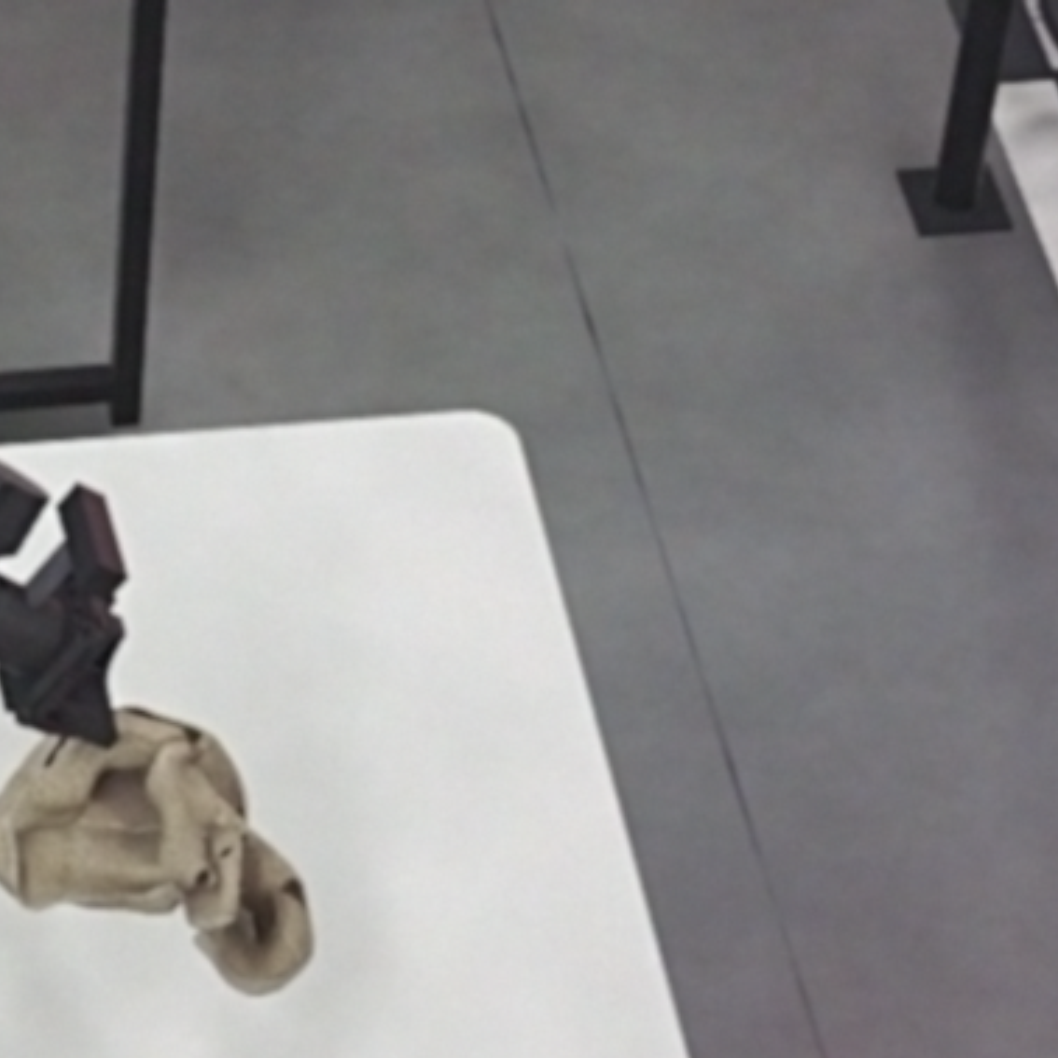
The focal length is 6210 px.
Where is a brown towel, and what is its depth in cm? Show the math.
Location: (247, 913)
Opposite edges: (11, 777), (304, 892)
Span in pixels = √((304 − 11)² + (892 − 777)²) = 315 px
Physical span ≈ 22.9 cm
Depth = focal length × physical span ÷ span in pixels = 6210 × 22.9 ÷ 315 = 451.5 cm
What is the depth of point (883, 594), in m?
5.988
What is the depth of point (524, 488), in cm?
492.2
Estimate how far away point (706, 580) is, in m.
5.991
